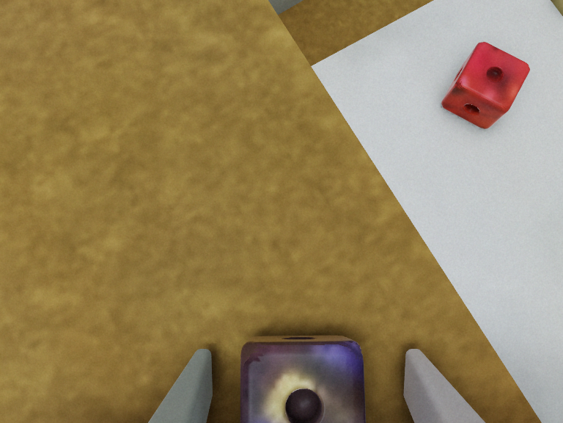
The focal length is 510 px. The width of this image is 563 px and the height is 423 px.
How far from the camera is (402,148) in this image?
31.6 cm

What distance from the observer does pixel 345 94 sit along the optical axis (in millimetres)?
324

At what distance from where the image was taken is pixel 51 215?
0.187 meters

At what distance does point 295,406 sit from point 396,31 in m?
0.262

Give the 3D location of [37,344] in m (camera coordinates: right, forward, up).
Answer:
(-0.086, 0.179, -0.047)

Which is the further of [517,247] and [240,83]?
[517,247]

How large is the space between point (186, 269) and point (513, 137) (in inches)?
9.19

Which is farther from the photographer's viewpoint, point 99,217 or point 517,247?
point 517,247

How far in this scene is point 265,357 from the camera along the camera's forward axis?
145 mm

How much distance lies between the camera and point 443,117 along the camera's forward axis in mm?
320

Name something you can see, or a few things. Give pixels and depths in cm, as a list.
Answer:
- red block [497,89]: 28.8 cm

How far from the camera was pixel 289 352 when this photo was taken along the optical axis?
14.5 cm

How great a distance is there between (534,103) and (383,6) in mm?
183

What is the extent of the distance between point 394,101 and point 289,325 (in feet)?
0.630

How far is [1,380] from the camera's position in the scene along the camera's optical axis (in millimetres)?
177

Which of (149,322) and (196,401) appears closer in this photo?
(196,401)

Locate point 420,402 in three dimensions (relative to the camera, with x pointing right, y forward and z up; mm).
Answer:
(41, 150, -57)

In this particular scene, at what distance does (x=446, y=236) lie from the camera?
30.6cm
